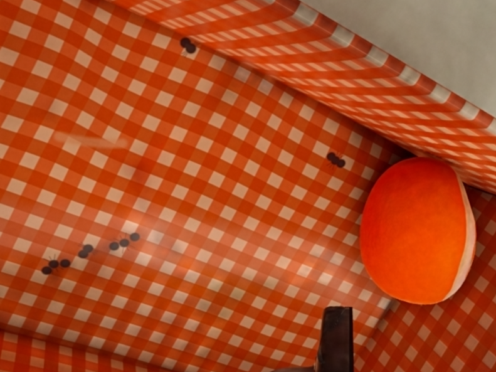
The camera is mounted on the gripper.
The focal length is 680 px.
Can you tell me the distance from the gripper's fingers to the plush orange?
7.2 centimeters
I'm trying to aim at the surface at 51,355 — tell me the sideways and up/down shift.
14.0 centimeters left and 4.7 centimeters down
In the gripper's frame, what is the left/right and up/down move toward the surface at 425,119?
0.5 centimeters left and 4.9 centimeters up
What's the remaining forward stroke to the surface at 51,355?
7.8 centimeters
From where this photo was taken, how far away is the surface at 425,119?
20.0 centimeters
